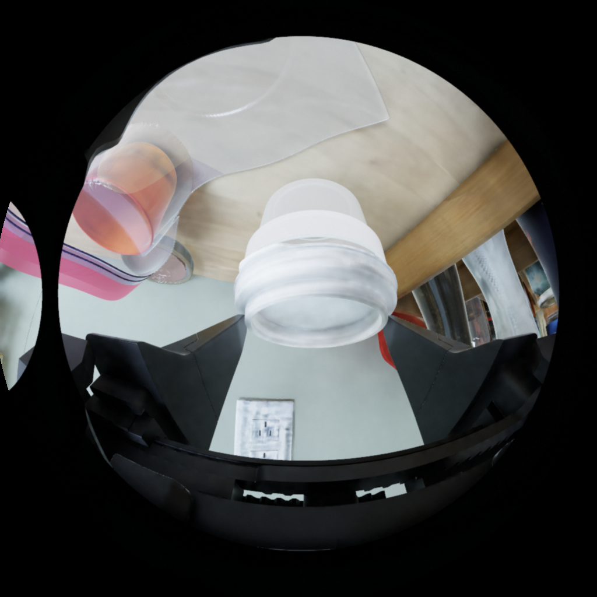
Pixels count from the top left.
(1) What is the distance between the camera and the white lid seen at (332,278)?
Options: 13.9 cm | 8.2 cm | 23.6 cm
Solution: 8.2 cm
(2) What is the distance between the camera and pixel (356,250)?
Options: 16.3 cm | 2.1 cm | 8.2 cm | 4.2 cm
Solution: 8.2 cm
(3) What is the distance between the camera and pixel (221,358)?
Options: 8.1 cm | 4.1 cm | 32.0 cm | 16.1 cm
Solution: 8.1 cm
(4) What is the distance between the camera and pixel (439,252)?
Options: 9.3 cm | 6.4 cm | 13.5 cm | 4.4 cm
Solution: 13.5 cm
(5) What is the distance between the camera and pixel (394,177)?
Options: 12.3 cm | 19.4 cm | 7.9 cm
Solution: 12.3 cm
